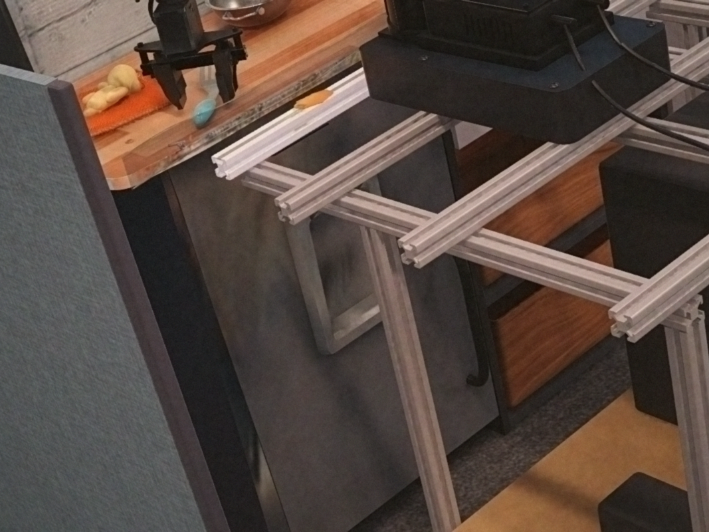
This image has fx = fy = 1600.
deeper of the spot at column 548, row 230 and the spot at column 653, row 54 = The spot at column 548, row 230.
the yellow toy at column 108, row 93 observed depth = 1.5 m.
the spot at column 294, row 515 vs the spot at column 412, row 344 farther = The spot at column 294, row 515.
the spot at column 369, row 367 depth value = 1.6 m.
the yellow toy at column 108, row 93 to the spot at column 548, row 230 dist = 0.6 m.
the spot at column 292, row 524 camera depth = 1.6 m.
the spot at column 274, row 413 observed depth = 1.6 m.
